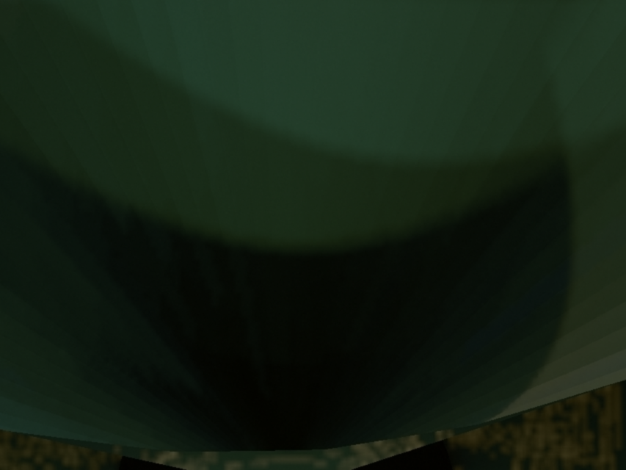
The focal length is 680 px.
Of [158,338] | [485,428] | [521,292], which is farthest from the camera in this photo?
[485,428]

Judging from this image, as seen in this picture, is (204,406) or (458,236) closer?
(458,236)

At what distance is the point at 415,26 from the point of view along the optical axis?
0.06m

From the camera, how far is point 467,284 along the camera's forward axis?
0.218ft

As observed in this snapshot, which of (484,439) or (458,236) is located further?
(484,439)

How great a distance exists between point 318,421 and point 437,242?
0.05 metres

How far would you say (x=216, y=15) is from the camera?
2.58 inches

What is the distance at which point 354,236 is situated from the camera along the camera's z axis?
0.08m

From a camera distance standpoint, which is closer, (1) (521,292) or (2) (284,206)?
(1) (521,292)

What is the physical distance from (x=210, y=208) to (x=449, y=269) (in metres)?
0.03

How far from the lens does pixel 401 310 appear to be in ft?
0.26

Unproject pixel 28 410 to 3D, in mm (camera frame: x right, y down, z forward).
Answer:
(-15, 9, 35)

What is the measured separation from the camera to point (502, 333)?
0.06m

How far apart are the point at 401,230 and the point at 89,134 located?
0.03m

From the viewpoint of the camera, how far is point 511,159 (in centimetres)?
6.0

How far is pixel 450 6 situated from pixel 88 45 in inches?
1.27

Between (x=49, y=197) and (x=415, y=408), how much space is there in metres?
0.04

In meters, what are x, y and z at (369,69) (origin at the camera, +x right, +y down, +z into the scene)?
(0.006, -0.017, 0.068)

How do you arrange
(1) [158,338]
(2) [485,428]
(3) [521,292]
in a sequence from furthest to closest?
(2) [485,428] → (1) [158,338] → (3) [521,292]

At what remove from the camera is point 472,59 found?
0.06 m

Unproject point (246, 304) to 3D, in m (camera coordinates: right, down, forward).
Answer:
(-0.009, 0.009, 0.091)

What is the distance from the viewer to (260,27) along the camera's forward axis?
67mm

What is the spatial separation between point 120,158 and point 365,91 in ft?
0.08
